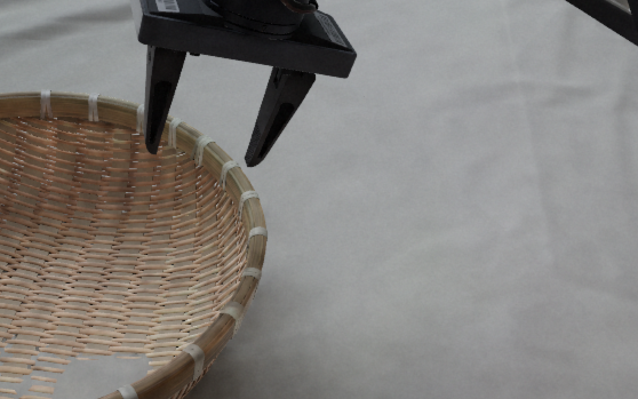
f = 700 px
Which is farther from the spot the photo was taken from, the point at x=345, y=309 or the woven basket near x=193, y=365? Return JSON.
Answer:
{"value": "point at x=345, y=309"}
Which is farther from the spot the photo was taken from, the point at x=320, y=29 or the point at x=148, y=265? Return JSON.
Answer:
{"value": "point at x=148, y=265"}
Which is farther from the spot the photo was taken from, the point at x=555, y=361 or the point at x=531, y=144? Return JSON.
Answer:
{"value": "point at x=531, y=144"}
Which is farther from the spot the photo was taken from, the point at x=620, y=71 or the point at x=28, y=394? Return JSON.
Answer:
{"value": "point at x=620, y=71"}
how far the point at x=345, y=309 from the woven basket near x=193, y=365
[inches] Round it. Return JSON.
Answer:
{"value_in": 7}
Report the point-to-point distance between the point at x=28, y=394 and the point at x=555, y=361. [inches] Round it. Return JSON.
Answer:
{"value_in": 13}
